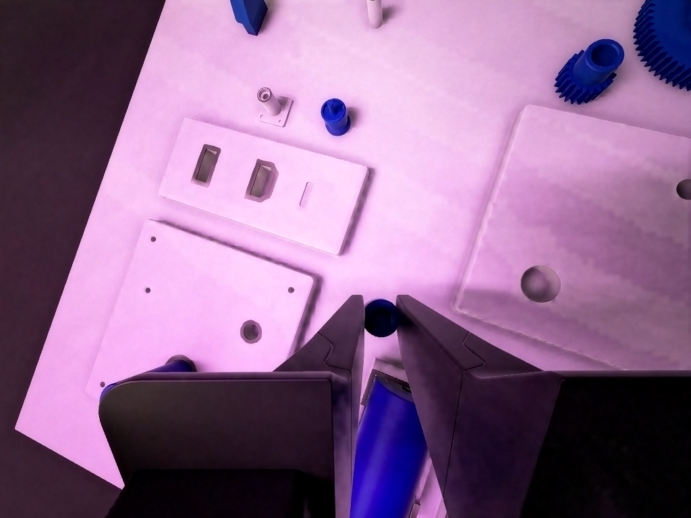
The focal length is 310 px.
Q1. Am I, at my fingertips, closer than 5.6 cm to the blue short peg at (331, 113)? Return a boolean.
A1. False

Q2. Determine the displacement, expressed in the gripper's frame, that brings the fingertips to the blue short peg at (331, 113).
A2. Left by 1.8 cm; up by 7.0 cm; forward by 8.2 cm

